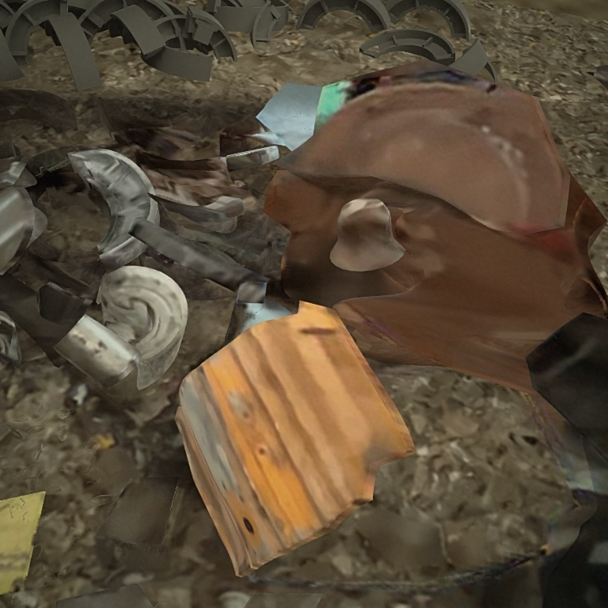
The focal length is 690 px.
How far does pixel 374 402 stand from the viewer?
1.411 ft

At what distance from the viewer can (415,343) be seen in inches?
19.47

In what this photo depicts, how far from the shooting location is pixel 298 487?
0.41 meters

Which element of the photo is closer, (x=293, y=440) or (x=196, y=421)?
(x=293, y=440)

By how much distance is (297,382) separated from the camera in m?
0.42

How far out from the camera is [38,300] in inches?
23.10

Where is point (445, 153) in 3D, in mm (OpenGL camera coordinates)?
(113, 120, -555)

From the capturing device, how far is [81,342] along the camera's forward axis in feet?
1.81

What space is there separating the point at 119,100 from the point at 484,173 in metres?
0.44

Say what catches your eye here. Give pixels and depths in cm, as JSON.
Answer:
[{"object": "orange corrugated sheet", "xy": [284, 414], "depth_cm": 41.5}, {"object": "pale curved metal housing", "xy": [152, 332], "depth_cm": 59.2}, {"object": "reddish-brown cover", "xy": [407, 166], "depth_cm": 57.4}]

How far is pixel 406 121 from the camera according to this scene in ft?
1.86

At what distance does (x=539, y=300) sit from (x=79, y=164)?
1.465 ft

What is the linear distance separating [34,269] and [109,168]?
12.3 cm

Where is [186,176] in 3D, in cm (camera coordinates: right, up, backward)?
(-12.3, 13.3, -72.9)

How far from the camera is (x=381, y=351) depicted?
576 mm

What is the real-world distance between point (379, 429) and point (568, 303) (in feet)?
0.83

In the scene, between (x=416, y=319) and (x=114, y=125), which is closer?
(x=416, y=319)
